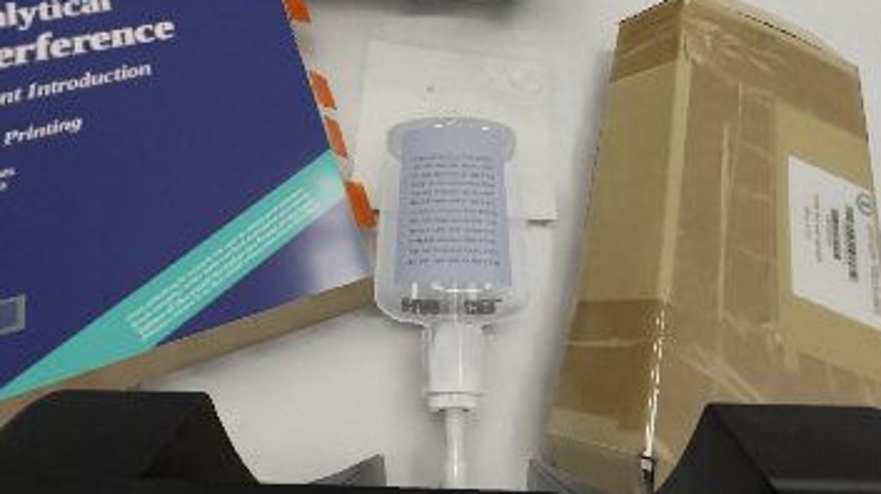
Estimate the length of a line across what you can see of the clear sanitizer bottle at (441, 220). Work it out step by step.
Real size: about 6.9 cm
Edges: (379, 220), (523, 220)
Apparent size = 523 - 379 = 144 px
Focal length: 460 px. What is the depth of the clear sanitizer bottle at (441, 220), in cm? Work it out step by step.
Distance = focal length * real size / apparent size = 460 * 6.9 / 144 = 22.0 cm
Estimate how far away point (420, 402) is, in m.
0.22
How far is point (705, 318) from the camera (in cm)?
18.7
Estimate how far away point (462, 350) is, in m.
0.19
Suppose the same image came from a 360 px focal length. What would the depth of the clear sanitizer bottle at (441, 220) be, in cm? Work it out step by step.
Distance = focal length * real size / apparent size = 360 * 6.9 / 144 = 17.2 cm
